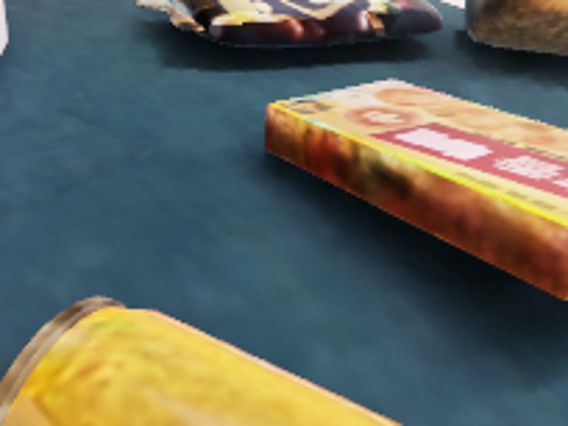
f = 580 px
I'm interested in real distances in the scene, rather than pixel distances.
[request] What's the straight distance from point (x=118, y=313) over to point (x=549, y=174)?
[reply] 6.6 in
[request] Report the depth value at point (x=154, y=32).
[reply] 16.2 in
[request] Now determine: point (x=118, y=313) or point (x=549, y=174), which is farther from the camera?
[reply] Point (x=549, y=174)
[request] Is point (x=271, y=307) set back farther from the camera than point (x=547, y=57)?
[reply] Nope
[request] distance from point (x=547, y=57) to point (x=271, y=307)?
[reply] 13.3 in
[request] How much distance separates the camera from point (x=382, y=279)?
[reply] 9.1 in
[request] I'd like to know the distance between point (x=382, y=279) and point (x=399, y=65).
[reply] 8.7 in
